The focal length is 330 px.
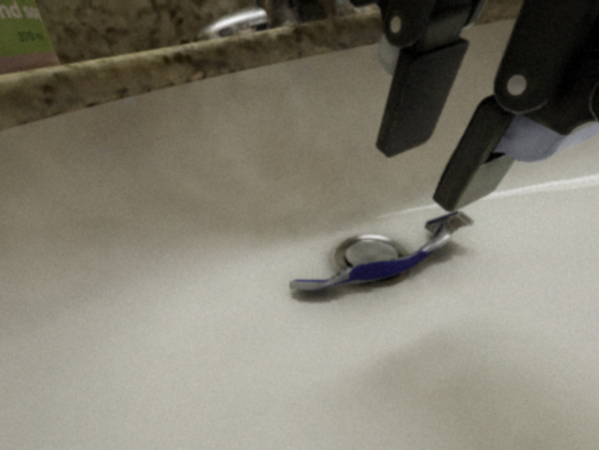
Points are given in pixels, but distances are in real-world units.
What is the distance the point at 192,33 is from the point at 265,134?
12.6 cm

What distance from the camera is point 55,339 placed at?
0.133m

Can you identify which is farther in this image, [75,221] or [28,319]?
[75,221]

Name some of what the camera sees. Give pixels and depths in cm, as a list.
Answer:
- razor (443, 229): 24.3 cm

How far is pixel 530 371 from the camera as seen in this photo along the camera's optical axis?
0.469 feet

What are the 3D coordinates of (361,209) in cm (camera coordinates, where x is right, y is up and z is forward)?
(5.2, 1.4, 29.6)

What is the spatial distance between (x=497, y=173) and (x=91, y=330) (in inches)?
6.80

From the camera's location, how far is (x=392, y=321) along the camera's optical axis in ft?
0.613

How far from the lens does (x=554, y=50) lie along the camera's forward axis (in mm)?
68

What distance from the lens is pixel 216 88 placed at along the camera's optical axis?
0.708ft

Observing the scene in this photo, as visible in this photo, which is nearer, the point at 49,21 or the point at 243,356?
the point at 243,356

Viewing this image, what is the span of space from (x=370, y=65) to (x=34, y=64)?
0.718 ft

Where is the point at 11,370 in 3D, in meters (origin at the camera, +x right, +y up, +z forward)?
(-0.108, -0.055, 0.114)

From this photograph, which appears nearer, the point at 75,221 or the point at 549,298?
the point at 75,221

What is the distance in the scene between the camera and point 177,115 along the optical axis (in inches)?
8.05

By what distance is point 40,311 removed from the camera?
0.443 feet

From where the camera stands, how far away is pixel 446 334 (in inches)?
6.63

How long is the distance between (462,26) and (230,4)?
0.817 feet
